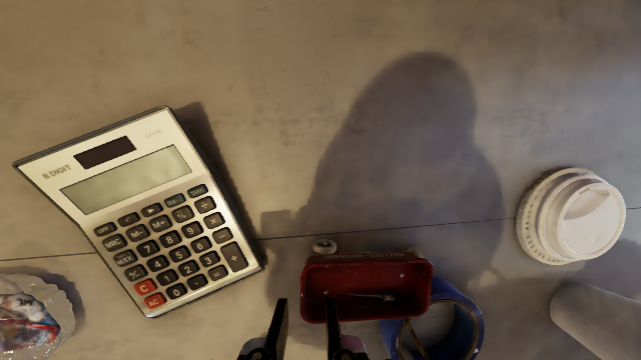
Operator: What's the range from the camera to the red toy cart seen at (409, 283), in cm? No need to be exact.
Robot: 17 centimeters
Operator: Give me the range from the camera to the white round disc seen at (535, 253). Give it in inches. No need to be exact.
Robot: 8 inches
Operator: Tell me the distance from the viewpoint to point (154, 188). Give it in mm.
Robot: 142 millimeters
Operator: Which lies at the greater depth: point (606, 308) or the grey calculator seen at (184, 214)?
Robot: point (606, 308)
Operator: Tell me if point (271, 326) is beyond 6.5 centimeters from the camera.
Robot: yep
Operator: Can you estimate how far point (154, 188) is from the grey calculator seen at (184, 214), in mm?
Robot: 28 millimeters
